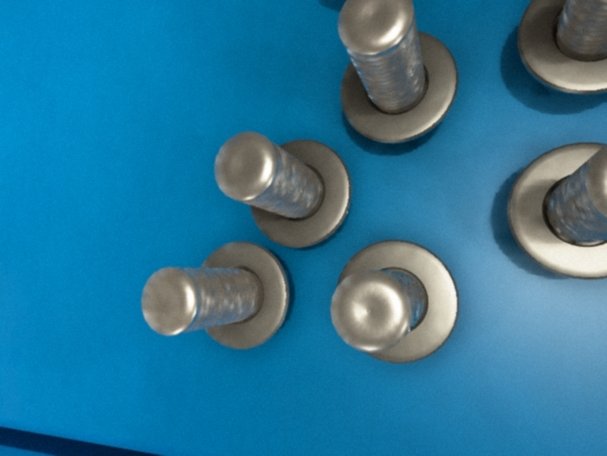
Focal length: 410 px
(1) What's the range from the camera to point column 373, row 68 (millimeters)?
Solution: As far as I can tell, point column 373, row 68 is 93 mm from the camera.
(2) How far away from the viewer does the metal fastener at column 444, row 87 sit (millimeters)?
Solution: The photo places the metal fastener at column 444, row 87 at a depth of 113 mm.
(3) Would point column 62, row 418 be farther from the viewpoint than point column 335, row 361? Yes or no?
Solution: yes
(4) please estimate depth for point column 190, row 431
In millimeters, please.
Solution: The camera's distance to point column 190, row 431 comes out to 144 mm.
(5) what is distance of point column 437, row 97 to the camera
In millimeters, please.
Solution: Seen from the camera, point column 437, row 97 lies at a depth of 113 mm.
(6) Tell me which of point column 169, row 136 and point column 276, row 359 is more distant from the lens.
Solution: Of point column 169, row 136 and point column 276, row 359, the one with the larger depth is point column 169, row 136.
(7) If you measured straight from the metal fastener at column 444, row 87 to point column 373, row 68 with a ruler, what would you get (millimeters)?
Solution: From the metal fastener at column 444, row 87 to point column 373, row 68 it is 30 mm.
(8) What is the Euclidean distance between point column 335, row 361 and point column 190, row 431 (millimeters)?
Solution: A string stretched from point column 335, row 361 to point column 190, row 431 would measure 59 mm.
